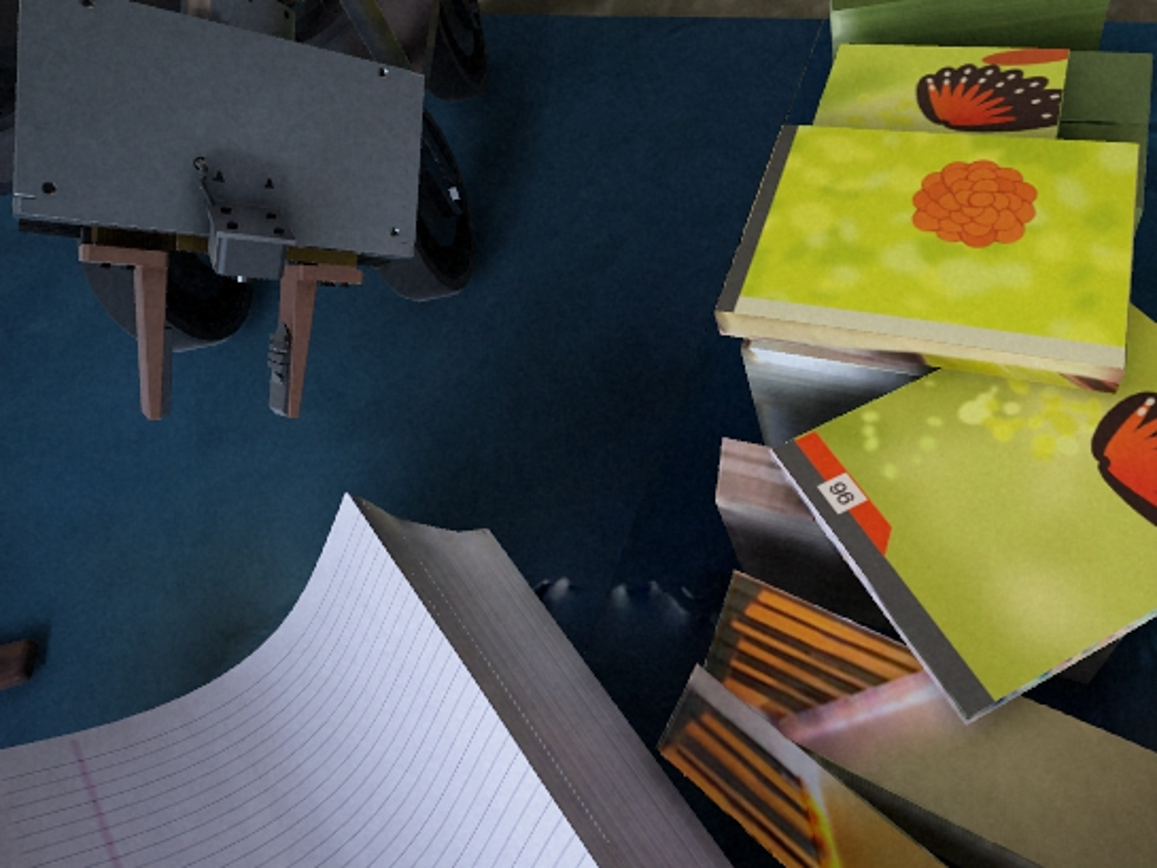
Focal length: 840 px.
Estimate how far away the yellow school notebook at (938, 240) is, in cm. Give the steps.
Real size ≈ 22.6 cm
Opposite edges: (751, 212), (1131, 269)
Size in the image = √((1131 - 751)² + (269 - 212)²) = 384 px
Depth = focal length · real size / size in the image = 840 · 22.6 / 384 = 49.4 cm
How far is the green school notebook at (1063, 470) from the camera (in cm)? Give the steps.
Real size ≈ 14.2 cm
Opposite edges: (1010, 378), (1149, 619)
Size in the image = √((1149 - 1010)² + (619 - 378)²) = 278 px
Depth = focal length · real size / size in the image = 840 · 14.2 / 278 = 42.9 cm
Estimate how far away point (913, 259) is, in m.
0.505
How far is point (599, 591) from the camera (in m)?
0.648
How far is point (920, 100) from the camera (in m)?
0.618
